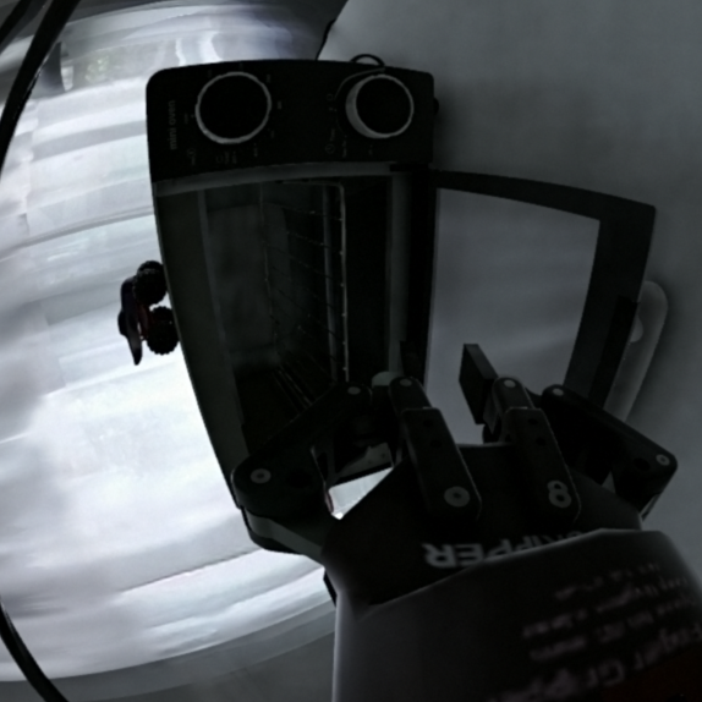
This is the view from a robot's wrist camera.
Question: Please report the distance between the lens and the spot at (400, 493).
Answer: ~82 mm

Question: How far apart are the spot at (604, 132) and the spot at (522, 542) in real space, point to point?
Answer: ~195 mm

Question: Estimate the distance from the camera to the spot at (637, 300).
Answer: ~113 mm

Question: Is the spot at (678, 537) located more distant from the camera compared to the spot at (522, 542)? True or false?
Answer: true

Question: Give me the range from the camera to the spot at (374, 133).
Answer: ~187 mm

